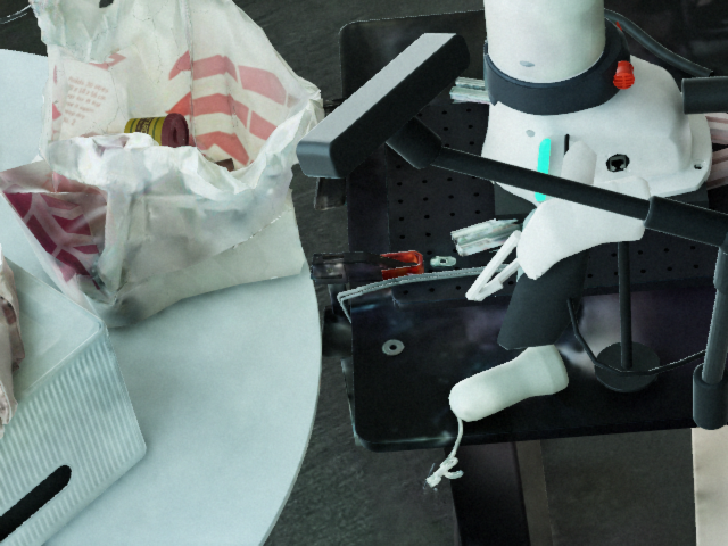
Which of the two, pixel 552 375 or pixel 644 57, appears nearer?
pixel 552 375

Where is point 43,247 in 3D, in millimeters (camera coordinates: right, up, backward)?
(-304, 24, -2235)

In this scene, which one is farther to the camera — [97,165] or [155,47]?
[155,47]

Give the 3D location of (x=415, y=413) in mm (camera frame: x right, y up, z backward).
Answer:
(47, -127, -2135)

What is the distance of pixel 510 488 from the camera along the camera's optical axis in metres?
2.572

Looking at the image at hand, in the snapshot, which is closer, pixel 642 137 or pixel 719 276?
pixel 719 276

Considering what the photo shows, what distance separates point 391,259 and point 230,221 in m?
0.162

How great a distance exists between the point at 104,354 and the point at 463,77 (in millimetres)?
553

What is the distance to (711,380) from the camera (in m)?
2.035

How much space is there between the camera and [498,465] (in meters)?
2.546

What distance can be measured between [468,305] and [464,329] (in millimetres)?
24

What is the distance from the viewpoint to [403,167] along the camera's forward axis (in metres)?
2.335

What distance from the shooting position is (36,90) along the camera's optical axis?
251.5 cm

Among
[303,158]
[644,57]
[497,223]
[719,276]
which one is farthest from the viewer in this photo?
[644,57]

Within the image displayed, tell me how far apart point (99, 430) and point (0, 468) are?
11.3 centimetres

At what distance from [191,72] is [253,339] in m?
0.308

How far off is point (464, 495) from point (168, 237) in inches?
22.32

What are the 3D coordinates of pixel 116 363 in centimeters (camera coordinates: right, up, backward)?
(-21.7, -7.9, -206.6)

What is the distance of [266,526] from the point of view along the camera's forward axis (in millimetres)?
2071

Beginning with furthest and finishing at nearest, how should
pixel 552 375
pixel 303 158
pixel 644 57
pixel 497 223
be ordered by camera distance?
1. pixel 644 57
2. pixel 497 223
3. pixel 552 375
4. pixel 303 158

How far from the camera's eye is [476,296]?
2087 mm

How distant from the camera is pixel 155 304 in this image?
7.402 ft

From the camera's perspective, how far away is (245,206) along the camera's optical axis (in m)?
2.165
